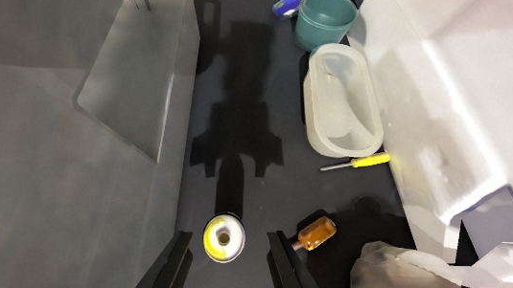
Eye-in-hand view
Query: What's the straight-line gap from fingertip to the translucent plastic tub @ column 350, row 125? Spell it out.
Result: Twenty-seven centimetres.
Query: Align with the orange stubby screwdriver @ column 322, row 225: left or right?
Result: Right.
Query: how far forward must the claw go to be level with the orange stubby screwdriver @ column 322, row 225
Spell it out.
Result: Nine centimetres.
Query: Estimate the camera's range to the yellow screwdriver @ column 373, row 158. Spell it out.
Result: Twenty-seven centimetres.
